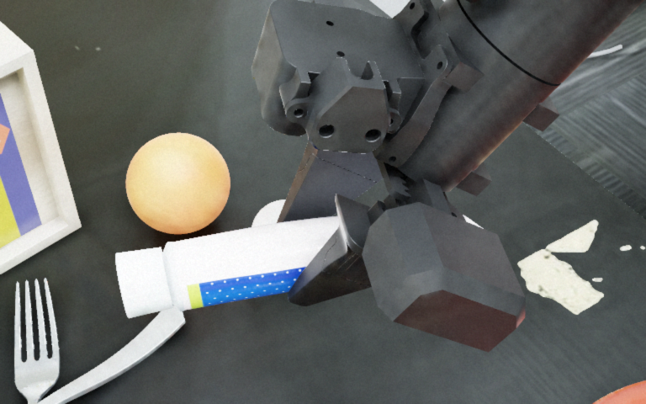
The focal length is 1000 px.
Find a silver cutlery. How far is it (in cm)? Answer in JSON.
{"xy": [30, 378], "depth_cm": 54.3}
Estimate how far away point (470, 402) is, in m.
0.53
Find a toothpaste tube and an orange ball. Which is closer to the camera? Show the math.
Toothpaste tube: at (202, 282), depth: about 45.1 cm
Orange ball: at (198, 176), depth: about 57.7 cm
Compare the depths: 45.1 < 57.7
Answer: toothpaste tube
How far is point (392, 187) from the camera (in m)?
0.40
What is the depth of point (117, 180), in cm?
65.1
